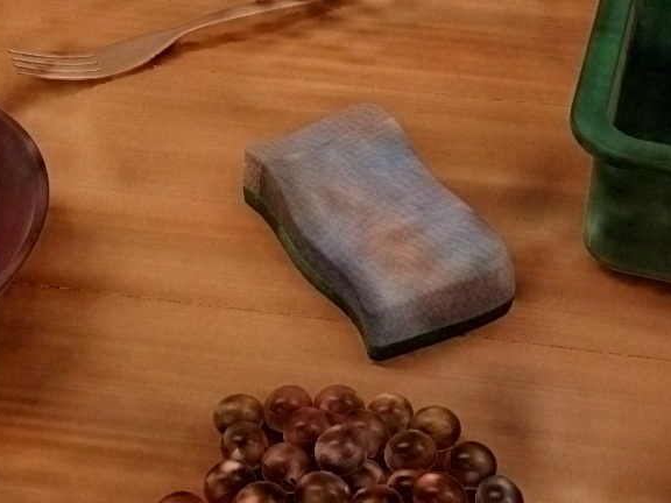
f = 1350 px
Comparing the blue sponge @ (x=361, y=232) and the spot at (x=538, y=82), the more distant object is the spot at (x=538, y=82).
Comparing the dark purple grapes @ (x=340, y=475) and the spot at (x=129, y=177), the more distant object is the spot at (x=129, y=177).
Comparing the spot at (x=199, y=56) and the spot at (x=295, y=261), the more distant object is the spot at (x=199, y=56).
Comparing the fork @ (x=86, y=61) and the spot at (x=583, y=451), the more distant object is the fork @ (x=86, y=61).
